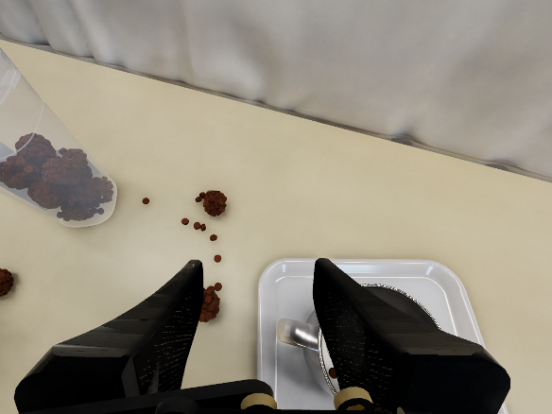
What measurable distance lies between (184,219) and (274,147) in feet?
0.480

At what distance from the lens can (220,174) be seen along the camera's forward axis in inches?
12.32

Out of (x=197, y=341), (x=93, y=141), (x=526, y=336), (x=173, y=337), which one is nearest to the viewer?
(x=173, y=337)

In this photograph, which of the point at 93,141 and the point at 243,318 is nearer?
the point at 243,318

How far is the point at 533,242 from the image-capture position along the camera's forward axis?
1.005ft

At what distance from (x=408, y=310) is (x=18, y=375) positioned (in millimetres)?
328

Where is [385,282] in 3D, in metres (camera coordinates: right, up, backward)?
(0.105, -0.073, -0.270)

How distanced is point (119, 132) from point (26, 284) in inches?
8.03

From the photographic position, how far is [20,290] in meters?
0.238

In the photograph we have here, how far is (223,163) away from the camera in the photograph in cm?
32.0

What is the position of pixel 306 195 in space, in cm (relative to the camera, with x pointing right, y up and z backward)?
(3.3, 1.6, -31.0)

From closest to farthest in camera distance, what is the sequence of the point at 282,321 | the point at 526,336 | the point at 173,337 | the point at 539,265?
the point at 173,337
the point at 282,321
the point at 526,336
the point at 539,265

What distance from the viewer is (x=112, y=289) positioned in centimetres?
24.7

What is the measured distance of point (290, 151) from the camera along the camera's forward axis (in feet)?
1.100

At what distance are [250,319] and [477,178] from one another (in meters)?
0.317

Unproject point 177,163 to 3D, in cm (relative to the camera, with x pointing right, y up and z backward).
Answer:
(-12.7, 5.6, -31.5)

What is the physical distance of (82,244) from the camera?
26.2 cm

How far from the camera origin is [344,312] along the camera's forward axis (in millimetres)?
94

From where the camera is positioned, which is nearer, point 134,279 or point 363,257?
point 134,279

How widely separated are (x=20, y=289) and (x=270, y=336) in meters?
0.253

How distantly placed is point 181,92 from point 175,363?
1.238 feet

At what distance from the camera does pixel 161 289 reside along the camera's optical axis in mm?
92

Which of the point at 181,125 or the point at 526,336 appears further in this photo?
the point at 181,125
